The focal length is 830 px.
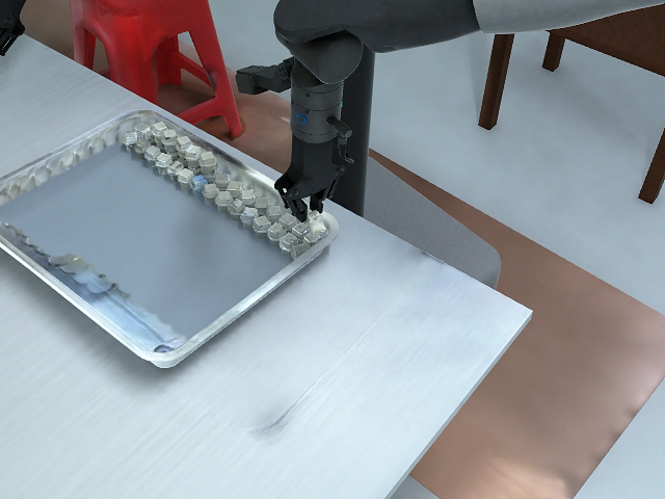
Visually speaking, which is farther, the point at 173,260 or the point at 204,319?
the point at 173,260

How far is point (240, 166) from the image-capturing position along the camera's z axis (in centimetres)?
122.6

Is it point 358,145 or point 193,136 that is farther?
point 358,145

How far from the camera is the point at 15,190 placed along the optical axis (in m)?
1.204

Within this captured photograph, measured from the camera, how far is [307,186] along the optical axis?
100.4cm

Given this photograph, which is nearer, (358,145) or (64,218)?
(64,218)

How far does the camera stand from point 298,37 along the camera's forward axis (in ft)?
2.688

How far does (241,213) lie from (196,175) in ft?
0.378

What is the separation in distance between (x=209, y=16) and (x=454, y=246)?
89.9 centimetres

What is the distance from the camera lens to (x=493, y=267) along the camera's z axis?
1.661 m

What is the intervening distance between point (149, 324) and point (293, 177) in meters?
0.268

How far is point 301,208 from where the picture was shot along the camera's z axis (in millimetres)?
1034

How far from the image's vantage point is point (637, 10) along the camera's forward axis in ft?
7.024

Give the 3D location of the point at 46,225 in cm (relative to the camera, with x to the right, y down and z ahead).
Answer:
(-40.8, -3.5, 118.8)

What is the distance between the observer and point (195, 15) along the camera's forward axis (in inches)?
81.10

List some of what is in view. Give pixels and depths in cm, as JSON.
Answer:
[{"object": "plastic plug", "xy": [314, 226], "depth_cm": 105.4}]

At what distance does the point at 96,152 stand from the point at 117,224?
15.9 centimetres

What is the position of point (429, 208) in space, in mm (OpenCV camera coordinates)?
(207, -87, 1775)
